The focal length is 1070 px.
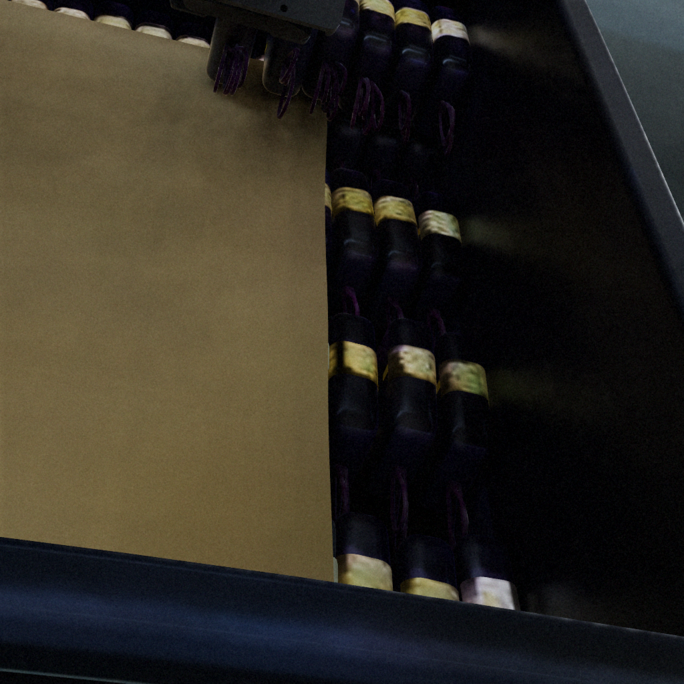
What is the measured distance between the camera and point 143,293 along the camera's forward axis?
1.691ft

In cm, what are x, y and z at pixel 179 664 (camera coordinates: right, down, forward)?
(-3.6, 7.2, 23.8)

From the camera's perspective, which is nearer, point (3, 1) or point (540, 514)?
point (540, 514)

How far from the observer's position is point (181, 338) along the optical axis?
0.50 meters

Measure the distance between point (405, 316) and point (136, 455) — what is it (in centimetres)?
24.2

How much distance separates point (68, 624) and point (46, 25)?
523 mm

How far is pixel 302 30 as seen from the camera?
58.1 cm

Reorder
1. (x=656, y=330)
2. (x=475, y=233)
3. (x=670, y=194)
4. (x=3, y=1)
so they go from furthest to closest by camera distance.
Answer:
(x=3, y=1)
(x=475, y=233)
(x=670, y=194)
(x=656, y=330)

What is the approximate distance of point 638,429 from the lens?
0.40m

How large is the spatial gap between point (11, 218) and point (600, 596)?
1.077ft

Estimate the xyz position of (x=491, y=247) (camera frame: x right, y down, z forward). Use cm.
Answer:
(8.2, -5.2, 59.0)

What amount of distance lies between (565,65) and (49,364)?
29.0 cm

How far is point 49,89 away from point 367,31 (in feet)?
0.64

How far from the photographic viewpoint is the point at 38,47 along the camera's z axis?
25.31 inches

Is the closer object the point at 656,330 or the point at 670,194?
the point at 656,330

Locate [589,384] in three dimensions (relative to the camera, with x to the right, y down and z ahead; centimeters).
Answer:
(10.2, 1.8, 44.1)

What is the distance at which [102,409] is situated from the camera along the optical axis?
17.87 inches

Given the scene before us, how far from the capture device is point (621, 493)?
398 mm

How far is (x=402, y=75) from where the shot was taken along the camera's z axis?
669mm

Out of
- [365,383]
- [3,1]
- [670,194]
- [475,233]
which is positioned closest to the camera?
[670,194]

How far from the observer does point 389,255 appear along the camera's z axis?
0.61 meters

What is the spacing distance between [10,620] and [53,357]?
25.7 cm

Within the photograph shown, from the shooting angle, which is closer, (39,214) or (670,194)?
(670,194)
